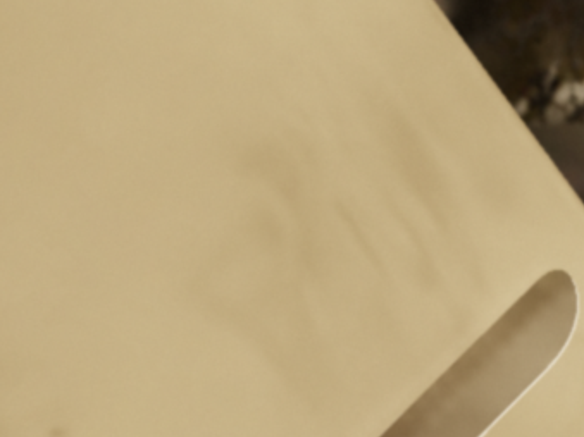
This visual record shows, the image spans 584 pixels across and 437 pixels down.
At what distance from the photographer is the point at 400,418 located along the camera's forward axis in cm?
21.3

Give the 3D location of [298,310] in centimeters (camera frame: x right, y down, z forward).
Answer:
(0.1, 1.6, 20.3)

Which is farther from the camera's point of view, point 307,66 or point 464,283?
point 464,283

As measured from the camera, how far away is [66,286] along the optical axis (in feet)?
0.61

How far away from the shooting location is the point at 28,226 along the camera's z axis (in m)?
0.18

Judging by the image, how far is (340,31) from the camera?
0.19 meters

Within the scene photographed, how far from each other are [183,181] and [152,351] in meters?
0.03

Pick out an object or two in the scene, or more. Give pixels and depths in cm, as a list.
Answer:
- yellow handled knife (533,315): 21.8 cm

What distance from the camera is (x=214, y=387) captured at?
0.661 ft

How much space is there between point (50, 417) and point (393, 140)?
74 mm

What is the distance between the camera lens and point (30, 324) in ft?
0.61

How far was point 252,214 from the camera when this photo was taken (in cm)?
19.4

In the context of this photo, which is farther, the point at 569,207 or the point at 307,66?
the point at 569,207

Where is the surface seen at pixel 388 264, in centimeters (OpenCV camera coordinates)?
(1.7, 0.8, 20.6)

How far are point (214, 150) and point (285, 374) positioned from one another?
0.04 meters

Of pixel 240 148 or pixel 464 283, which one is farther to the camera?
pixel 464 283

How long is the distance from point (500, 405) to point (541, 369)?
0.034 ft

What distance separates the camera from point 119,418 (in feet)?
0.65
